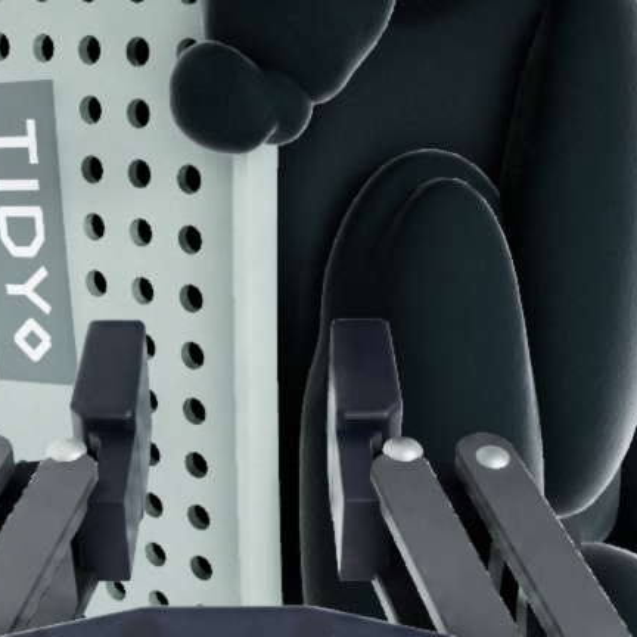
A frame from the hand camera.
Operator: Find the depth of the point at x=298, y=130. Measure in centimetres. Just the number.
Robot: 18.2
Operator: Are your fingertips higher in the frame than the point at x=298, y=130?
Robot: no
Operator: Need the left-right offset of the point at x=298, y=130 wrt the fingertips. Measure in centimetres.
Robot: 0.9 right
